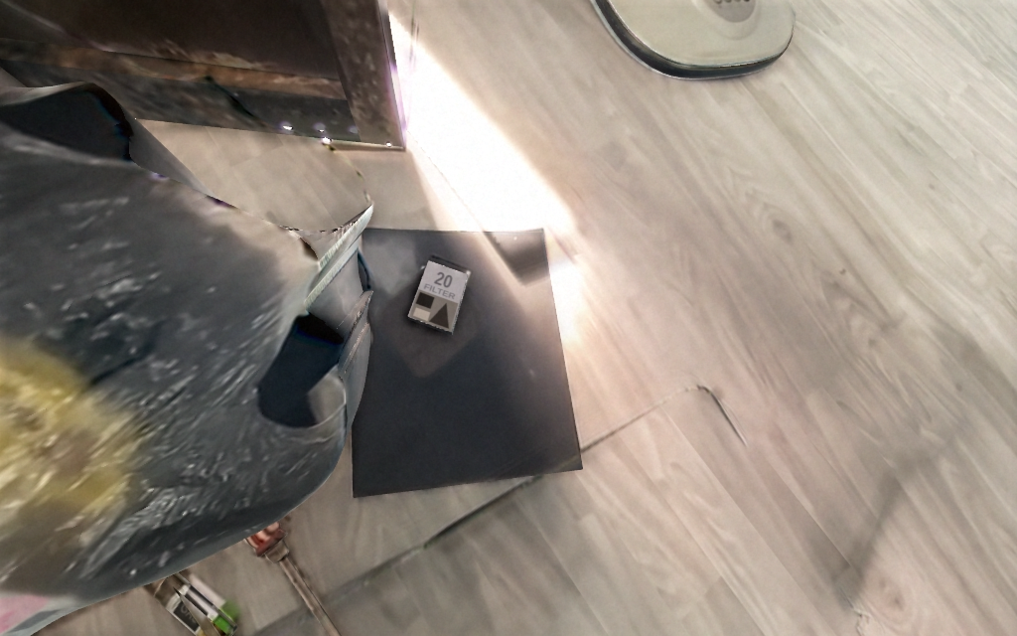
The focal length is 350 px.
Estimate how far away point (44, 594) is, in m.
0.19
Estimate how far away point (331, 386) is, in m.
0.27
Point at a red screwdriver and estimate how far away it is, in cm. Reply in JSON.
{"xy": [275, 543], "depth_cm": 30.4}
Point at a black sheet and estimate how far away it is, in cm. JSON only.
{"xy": [508, 429], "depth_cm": 37.3}
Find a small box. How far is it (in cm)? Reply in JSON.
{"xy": [432, 312], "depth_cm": 38.1}
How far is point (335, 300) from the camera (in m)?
0.31
